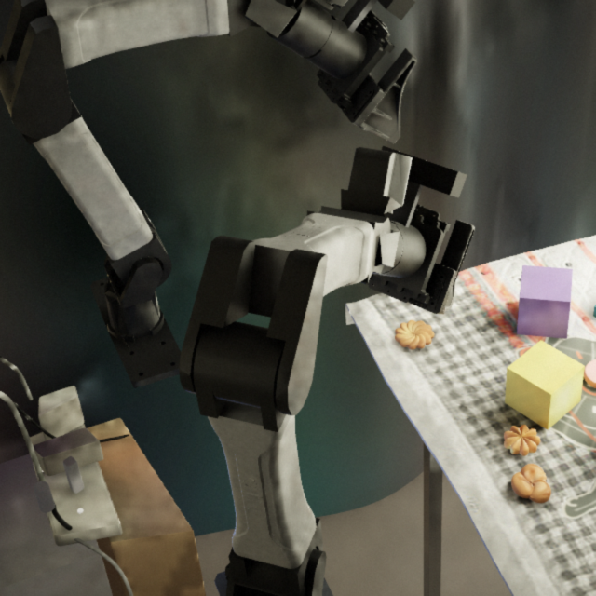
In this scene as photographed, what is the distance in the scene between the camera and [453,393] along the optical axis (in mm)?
1465

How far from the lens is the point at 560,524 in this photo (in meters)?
1.315

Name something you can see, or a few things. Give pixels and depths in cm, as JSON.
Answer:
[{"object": "swirl cookie", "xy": [415, 338], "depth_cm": 152.4}, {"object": "purple cube", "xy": [550, 298], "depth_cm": 148.4}, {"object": "pretzel cookie", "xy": [531, 473], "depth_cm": 135.5}, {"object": "flower cookie", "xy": [527, 440], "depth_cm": 138.6}, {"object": "pale cable", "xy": [15, 412], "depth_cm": 151.3}, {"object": "yellow cube", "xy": [533, 388], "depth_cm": 139.2}]

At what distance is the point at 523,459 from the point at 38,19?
689mm

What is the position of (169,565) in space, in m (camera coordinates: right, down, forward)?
(-0.175, 0.367, 1.736)

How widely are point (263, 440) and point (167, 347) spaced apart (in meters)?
0.559

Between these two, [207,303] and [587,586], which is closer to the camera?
[207,303]

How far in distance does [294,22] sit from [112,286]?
0.396 metres

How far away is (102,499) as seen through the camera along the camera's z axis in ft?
5.600

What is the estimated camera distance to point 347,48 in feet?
4.624

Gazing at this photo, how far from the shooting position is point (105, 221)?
1.437 meters

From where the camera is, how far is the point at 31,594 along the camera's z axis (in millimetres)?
1674

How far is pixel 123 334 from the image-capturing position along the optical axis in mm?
1552

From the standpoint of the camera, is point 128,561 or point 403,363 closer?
point 403,363

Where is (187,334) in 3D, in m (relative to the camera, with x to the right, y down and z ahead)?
(-0.085, 0.028, 0.974)

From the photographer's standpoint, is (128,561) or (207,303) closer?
(207,303)

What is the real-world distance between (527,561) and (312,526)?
27.2cm

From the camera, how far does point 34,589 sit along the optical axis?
65.73 inches
